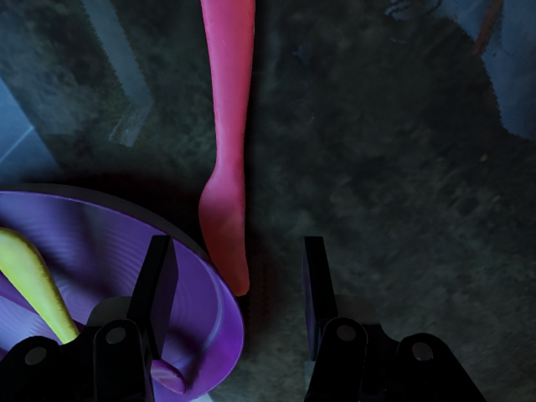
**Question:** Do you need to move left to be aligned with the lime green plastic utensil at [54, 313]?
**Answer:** Yes

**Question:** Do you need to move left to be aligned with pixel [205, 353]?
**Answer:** Yes

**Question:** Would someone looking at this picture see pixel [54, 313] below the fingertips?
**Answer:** Yes

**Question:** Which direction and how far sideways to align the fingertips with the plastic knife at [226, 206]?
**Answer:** 8 mm left

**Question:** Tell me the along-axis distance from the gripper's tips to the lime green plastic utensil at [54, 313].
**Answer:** 15 mm

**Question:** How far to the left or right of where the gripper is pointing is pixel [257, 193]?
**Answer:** 6 mm right

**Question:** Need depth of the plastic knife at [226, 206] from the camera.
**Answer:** 188 mm

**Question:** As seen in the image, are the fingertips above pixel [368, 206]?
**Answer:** No

